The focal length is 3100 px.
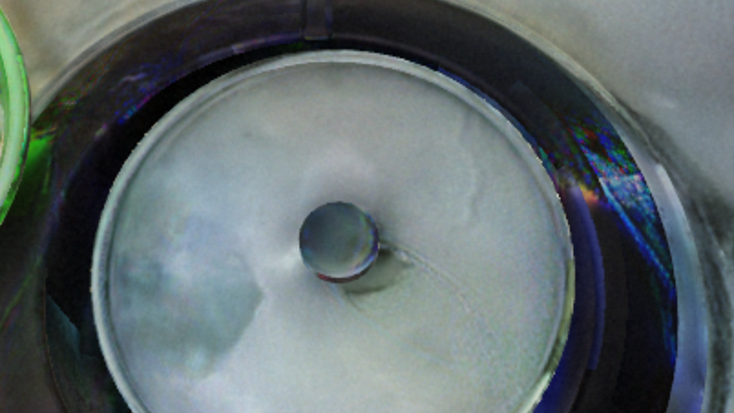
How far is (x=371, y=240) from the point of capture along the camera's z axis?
1.548 m

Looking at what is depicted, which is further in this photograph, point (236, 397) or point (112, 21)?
point (112, 21)

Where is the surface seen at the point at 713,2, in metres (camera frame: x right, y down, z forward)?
(0.197, -0.116, 1.766)

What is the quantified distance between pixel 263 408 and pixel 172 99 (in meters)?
0.221

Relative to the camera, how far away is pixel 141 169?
162.1 cm

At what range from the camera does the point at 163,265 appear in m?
1.589

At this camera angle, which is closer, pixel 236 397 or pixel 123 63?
pixel 236 397

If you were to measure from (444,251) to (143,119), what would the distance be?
21.3 centimetres

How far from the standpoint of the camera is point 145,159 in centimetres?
162.4

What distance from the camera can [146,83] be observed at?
5.540ft

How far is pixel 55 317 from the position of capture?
167.0cm

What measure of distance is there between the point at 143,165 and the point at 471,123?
0.173m

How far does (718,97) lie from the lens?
174.6cm

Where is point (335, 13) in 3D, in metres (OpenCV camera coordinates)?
(-0.018, -0.106, 1.704)

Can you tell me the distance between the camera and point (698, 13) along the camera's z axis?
5.786 feet

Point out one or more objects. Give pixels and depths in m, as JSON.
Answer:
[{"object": "metal pot lid", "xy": [420, 271], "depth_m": 1.574}]

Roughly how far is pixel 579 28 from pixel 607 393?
23.8 cm
